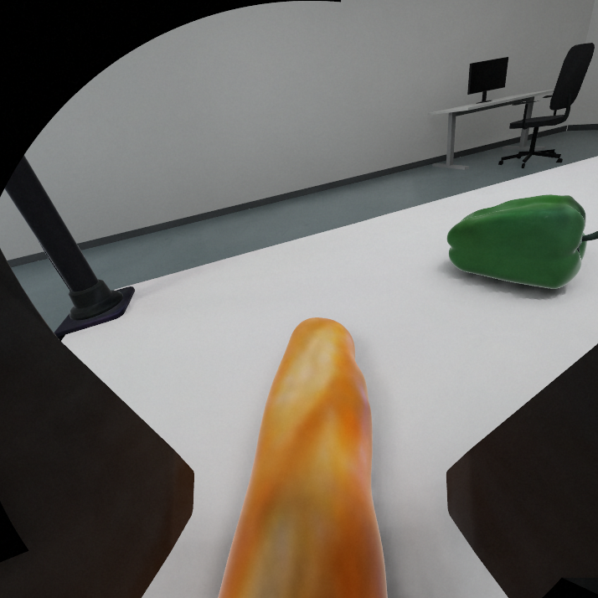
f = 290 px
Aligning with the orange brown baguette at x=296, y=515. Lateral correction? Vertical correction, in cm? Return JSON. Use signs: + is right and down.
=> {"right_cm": -0.8, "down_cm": 1.5}
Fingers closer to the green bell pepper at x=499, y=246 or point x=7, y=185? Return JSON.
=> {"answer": "green bell pepper at x=499, y=246"}
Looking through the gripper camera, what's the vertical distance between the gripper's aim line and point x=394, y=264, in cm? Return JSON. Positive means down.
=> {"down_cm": -10.1}
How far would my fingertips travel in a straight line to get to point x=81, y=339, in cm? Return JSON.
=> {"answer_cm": 31.0}
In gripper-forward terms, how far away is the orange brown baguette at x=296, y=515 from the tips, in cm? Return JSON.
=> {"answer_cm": 1.3}
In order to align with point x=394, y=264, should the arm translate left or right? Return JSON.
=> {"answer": "right"}
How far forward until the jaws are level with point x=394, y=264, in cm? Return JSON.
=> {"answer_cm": 22.2}
